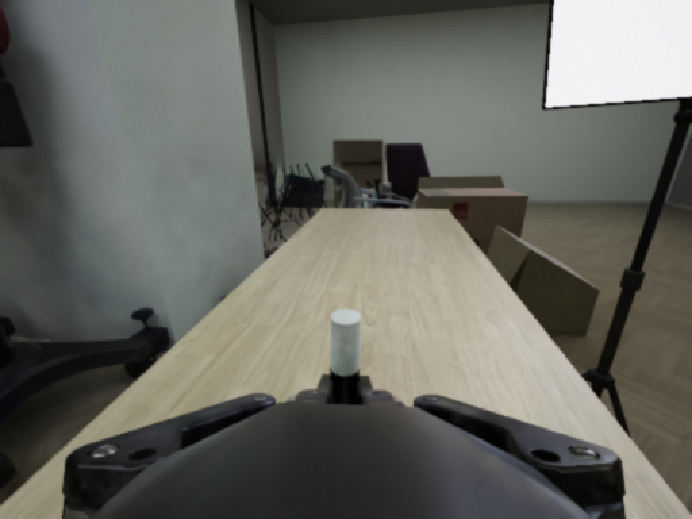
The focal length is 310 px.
Q1. Can you tell if the grey chair seen at (349, 187) is closer to the camera than the light stand seen at (630, 281)?
A1. Nope

Q2. Need to know how much deeper point (158, 203) is than point (256, 402).
A2. 116 centimetres

Q3. quick q: point (246, 230) under 400 centimetres from the cam?
A3. Yep

